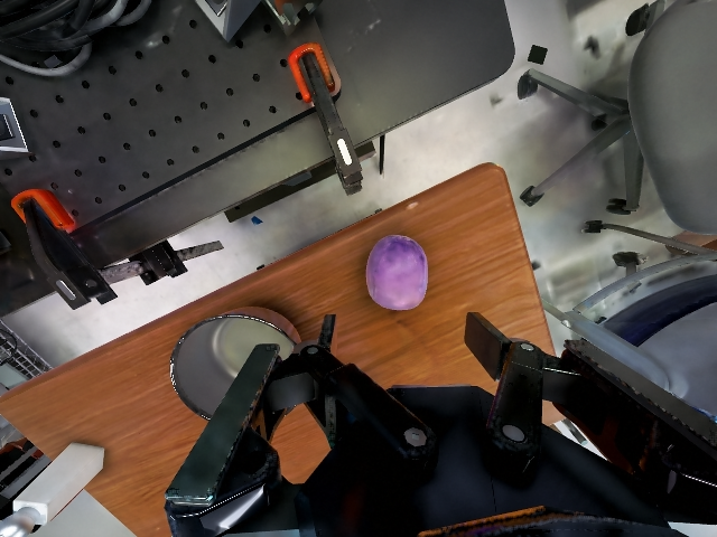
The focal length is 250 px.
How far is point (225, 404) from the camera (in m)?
0.075
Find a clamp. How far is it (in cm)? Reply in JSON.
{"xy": [48, 228], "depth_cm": 21.5}
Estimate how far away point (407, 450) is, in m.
0.061
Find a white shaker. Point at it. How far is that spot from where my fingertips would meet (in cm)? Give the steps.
Where the fingertips would meet: at (398, 319), depth ≈ 16.6 cm
White shaker: at (84, 465), depth ≈ 27.2 cm
Forward = object depth − fingertip depth = 27.2 − 16.6 = 10.6 cm
Right of the fingertips ≈ -32.6 cm
Down from the fingertips ≈ 18.2 cm
Straight-line distance = √(forward² + right² + down²) = √(10.6² + (-32.6)² + 18.2²) = 38.8 cm
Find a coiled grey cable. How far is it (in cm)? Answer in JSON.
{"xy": [111, 20], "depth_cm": 17.5}
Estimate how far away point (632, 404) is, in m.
0.079
